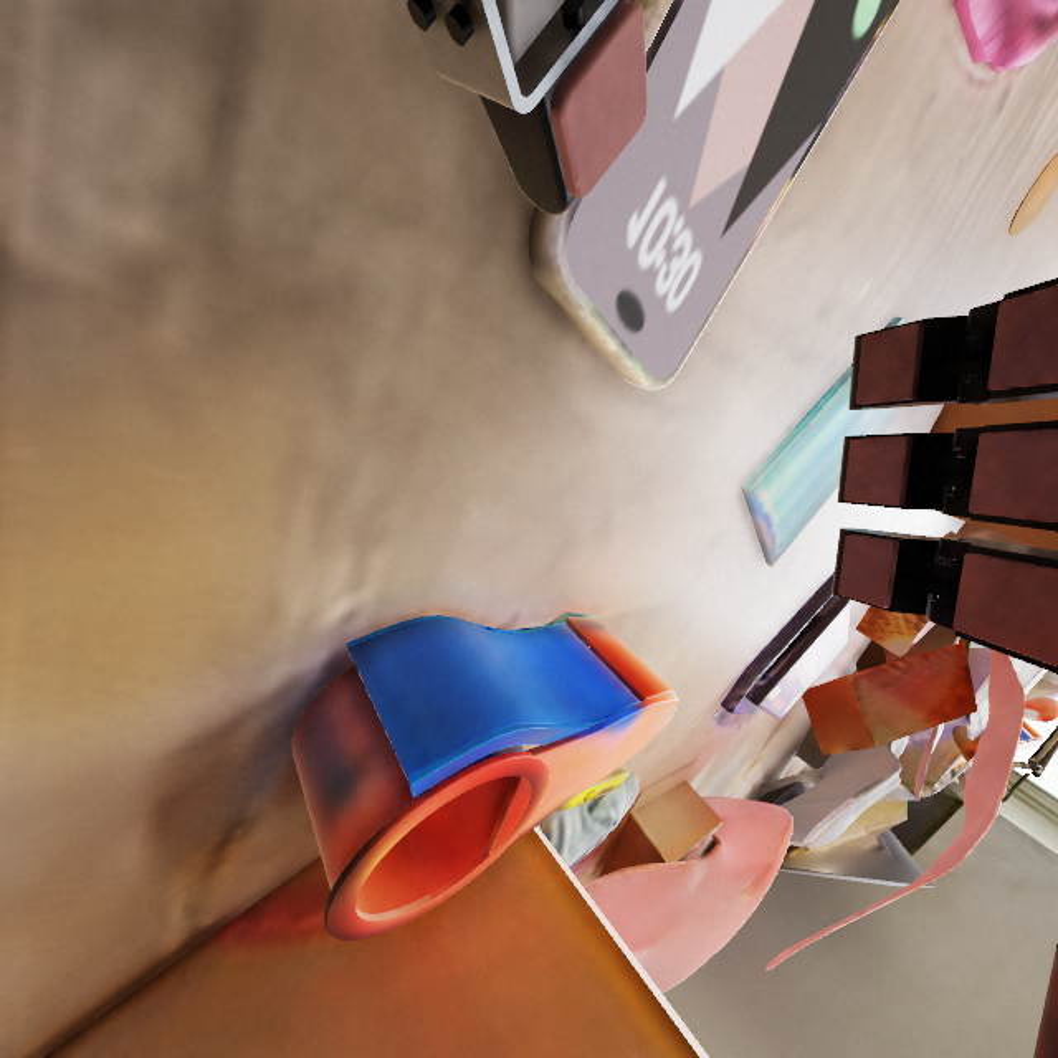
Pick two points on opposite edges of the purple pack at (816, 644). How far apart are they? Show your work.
True size ≈ 15.3 cm
Edges: (761, 709), (849, 607)
Apparent size = √((849 − 761)² + (709 − 607)²) = 135 px
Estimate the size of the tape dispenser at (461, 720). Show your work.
True size ≈ 15.2 cm
Edges: (315, 834), (596, 616)
Apparent size = √((596 − 315)² + (834 − 616)²) = 356 px
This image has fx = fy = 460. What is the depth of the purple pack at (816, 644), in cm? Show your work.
Distance = focal length × true size ÷ apparent size = 460 × 15.3 ÷ 135 = 52.1 cm
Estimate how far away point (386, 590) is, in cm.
16.8
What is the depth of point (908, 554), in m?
0.157
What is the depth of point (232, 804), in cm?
17.9
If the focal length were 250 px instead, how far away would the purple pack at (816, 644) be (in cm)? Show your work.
Distance = focal length × true size ÷ apparent size = 250 × 15.3 ÷ 135 = 28.3 cm
